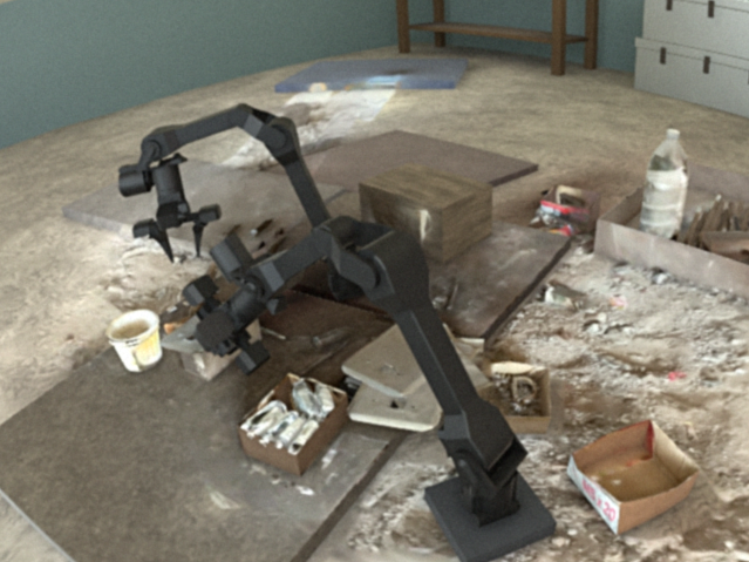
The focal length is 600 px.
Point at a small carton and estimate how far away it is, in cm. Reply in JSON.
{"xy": [586, 204], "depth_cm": 167.2}
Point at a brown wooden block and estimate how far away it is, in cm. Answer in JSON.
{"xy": [428, 196], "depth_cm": 137.1}
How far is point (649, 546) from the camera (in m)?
0.75
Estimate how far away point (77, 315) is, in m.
1.39
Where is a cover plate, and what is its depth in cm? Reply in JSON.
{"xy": [421, 421], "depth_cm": 90.1}
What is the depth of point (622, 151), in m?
2.16
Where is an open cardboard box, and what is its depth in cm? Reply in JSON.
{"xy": [515, 368], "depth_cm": 107.5}
